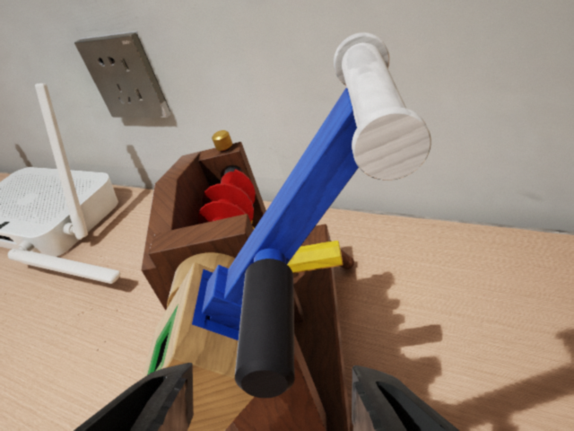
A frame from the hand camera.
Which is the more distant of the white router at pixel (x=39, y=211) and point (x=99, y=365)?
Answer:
white router at pixel (x=39, y=211)
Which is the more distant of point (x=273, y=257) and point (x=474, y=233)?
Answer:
point (x=474, y=233)
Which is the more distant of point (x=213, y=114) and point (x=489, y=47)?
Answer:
point (x=213, y=114)
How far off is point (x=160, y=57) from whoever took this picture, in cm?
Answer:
46.3
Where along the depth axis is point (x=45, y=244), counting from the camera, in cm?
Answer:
52.6
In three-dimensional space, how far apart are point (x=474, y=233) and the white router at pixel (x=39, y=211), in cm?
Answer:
47.0
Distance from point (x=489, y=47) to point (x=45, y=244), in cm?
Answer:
46.8
